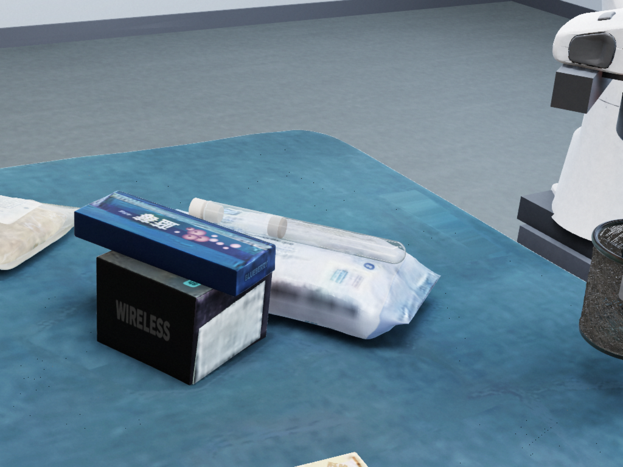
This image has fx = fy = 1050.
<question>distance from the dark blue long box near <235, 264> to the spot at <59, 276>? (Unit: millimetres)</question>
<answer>243 mm</answer>
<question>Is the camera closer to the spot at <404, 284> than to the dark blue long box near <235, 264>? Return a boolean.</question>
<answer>False</answer>
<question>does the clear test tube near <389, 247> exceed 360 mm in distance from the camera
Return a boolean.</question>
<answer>True</answer>
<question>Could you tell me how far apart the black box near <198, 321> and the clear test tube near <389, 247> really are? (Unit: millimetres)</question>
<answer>191 mm</answer>
